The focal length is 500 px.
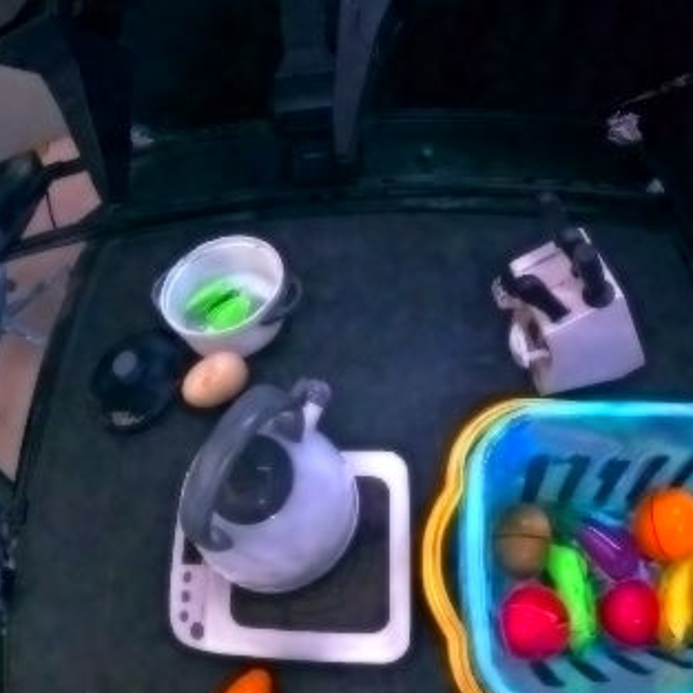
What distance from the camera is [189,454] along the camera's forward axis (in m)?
0.416

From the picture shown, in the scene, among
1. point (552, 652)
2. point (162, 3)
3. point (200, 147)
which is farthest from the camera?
point (200, 147)

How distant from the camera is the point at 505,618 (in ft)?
0.884

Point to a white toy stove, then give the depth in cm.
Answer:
[357,598], 30.5 cm

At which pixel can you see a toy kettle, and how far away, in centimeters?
(308,541), 28.3 centimeters

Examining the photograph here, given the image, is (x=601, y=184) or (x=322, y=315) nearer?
(x=322, y=315)

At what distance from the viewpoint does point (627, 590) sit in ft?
0.887

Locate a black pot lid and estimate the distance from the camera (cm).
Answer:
[116, 401], 43.8 cm

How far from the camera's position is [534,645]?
9.89 inches

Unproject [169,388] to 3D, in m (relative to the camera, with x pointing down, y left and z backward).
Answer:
(0.034, 0.165, -0.441)

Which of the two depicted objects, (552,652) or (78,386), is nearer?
(552,652)

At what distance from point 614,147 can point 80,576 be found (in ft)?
2.745

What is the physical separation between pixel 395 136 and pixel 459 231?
213 millimetres

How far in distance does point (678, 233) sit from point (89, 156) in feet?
1.962

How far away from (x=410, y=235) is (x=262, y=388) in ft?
1.043

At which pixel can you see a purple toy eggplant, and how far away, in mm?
(587,532), 314 mm

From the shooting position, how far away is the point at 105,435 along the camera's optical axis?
0.437m

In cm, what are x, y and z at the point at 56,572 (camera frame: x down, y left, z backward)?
(18.7, 27.3, -36.8)

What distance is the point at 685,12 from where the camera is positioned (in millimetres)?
424

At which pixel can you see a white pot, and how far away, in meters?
[264,311], 0.423 meters

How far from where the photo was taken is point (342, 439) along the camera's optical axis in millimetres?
408

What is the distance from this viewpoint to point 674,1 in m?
0.427
